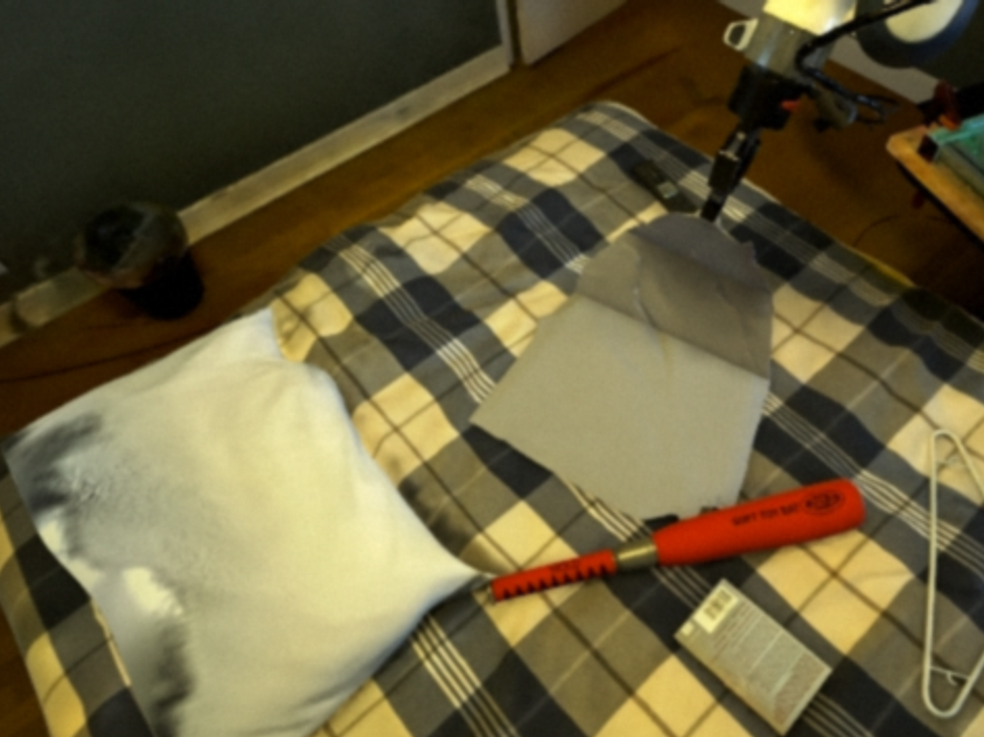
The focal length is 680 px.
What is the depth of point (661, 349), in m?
1.142
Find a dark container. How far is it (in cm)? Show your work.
Location: (158, 268)
Endpoints: (122, 295), (173, 212)
Apparent size = √((173 - 122)² + (295 - 212)²) = 97 px
True size ≈ 27.4 cm
Depth = focal length × true size / apparent size = 680 × 27.4 / 97 = 192.1 cm
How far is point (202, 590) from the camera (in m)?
0.828
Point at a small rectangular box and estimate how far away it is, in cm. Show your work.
Location: (729, 654)
Endpoints: (727, 687), (779, 625)
Apparent size = √((779 - 727)² + (687 - 625)²) = 81 px
True size ≈ 10.6 cm
Depth = focal length × true size / apparent size = 680 × 10.6 / 81 = 89.0 cm
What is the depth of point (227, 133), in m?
2.123
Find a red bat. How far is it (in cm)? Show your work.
Location: (667, 547)
Endpoints: (488, 594), (863, 500)
Apparent size = √((863 - 488)² + (594 - 500)²) = 387 px
True size ≈ 52.8 cm
Depth = focal length × true size / apparent size = 680 × 52.8 / 387 = 92.8 cm
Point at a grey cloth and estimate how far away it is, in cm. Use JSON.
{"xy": [677, 331], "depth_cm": 113.9}
